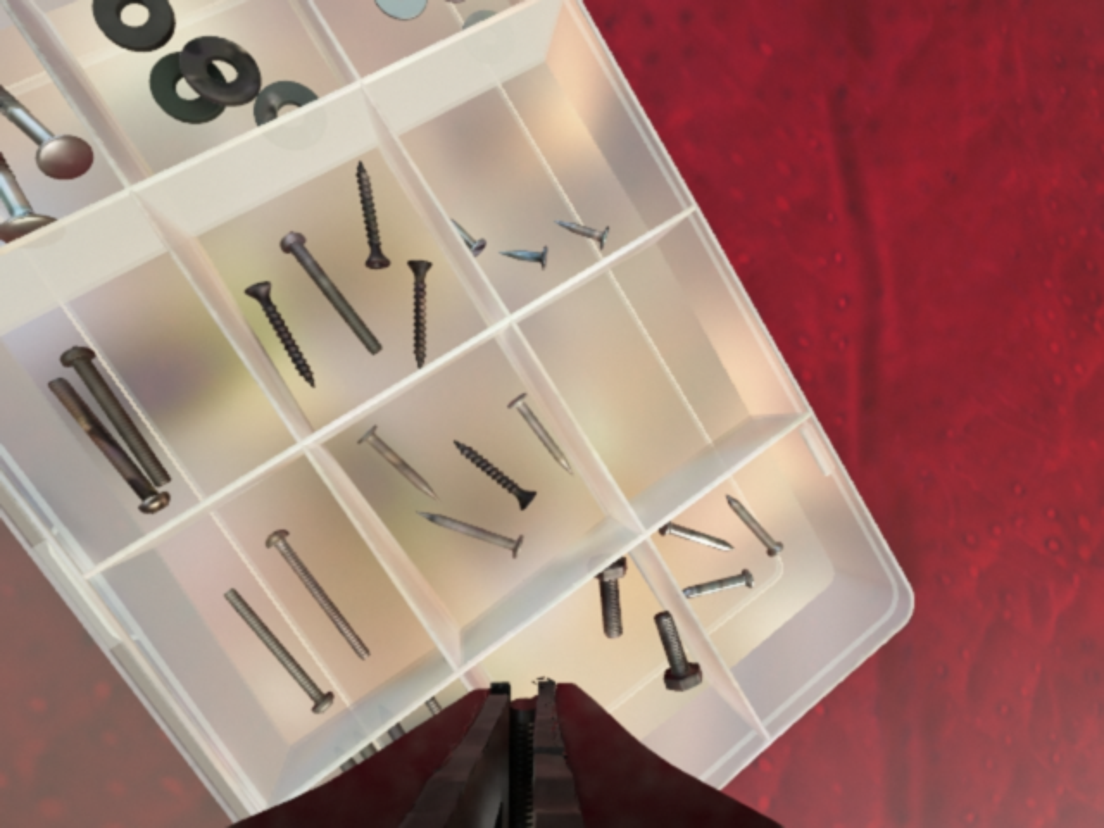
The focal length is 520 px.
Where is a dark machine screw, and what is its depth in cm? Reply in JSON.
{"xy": [100, 435], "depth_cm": 11.7}
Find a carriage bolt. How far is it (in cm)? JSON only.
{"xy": [75, 152], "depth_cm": 11.4}
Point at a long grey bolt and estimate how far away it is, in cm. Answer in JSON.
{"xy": [259, 628], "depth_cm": 12.4}
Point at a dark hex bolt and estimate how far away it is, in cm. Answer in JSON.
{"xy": [611, 611], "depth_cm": 13.9}
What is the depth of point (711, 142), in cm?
15.7
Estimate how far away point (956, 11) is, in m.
0.176
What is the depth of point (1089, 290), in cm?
18.6
